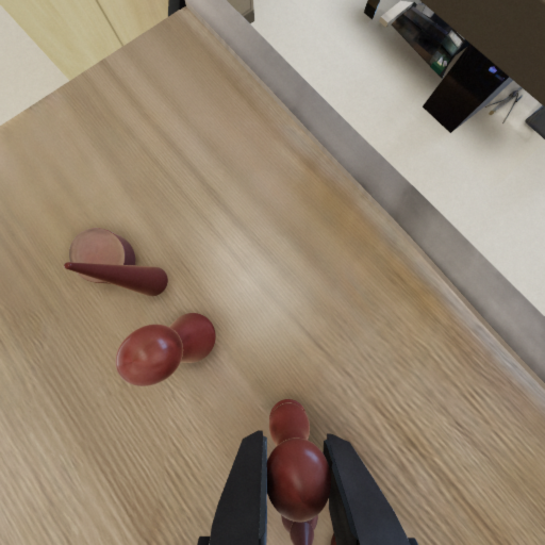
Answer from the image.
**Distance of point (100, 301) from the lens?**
17.4 cm

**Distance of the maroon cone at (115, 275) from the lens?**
12.7 cm

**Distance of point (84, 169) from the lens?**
19.1 cm

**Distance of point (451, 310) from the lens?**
17.2 cm

